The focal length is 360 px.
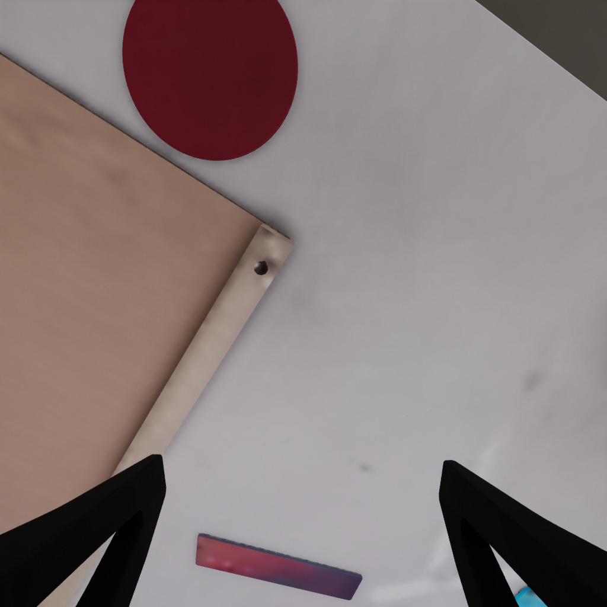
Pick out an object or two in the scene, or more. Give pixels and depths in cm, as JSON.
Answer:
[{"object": "red round coaster", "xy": [209, 82], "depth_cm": 18.7}, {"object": "flat rectangular strip", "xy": [245, 561], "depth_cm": 28.5}]

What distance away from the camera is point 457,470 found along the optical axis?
9.6 cm

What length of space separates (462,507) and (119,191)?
8.36 inches

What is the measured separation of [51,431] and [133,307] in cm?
11.2

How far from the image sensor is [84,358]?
0.232 metres

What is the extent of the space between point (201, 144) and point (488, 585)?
21.2cm

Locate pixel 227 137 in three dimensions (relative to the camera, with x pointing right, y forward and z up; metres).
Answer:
(-0.041, 0.195, 0.089)

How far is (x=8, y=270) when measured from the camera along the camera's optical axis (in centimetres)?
21.5

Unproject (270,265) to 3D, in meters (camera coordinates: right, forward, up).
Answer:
(-0.018, 0.198, 0.021)

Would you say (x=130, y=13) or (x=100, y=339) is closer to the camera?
(x=130, y=13)

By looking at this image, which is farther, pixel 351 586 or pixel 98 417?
pixel 351 586

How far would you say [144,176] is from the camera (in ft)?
0.653

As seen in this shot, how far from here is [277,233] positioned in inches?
7.94

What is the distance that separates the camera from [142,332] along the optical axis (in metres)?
0.226

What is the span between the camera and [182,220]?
206 millimetres

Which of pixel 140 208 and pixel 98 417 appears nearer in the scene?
pixel 140 208

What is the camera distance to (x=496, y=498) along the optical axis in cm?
8.0

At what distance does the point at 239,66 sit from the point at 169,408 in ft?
0.646
